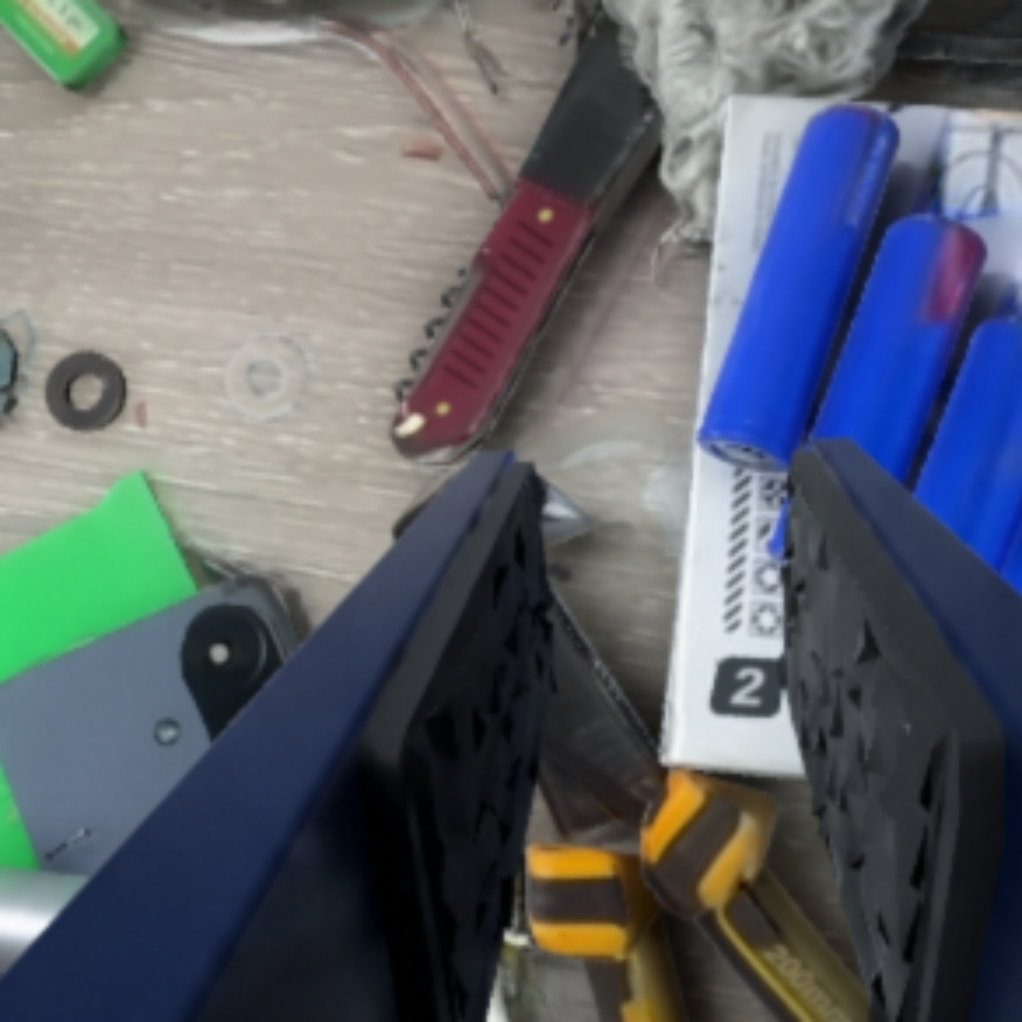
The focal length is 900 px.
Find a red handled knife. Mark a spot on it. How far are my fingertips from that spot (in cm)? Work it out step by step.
Where the fingertips would meet: at (665, 577), depth ≈ 9.0 cm
Red handled knife: at (596, 159), depth ≈ 19.3 cm
Forward = object depth - fingertip depth = 19.3 - 9.0 = 10.3 cm
Right of the fingertips ≈ -0.9 cm
Down from the fingertips ≈ -9.3 cm
Straight-line distance = √(forward² + right² + down²) = √(10.3² + (-0.9)² + (-9.3)²) = 13.9 cm
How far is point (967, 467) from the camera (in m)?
0.157
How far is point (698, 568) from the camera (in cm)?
17.4
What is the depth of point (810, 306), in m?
0.157
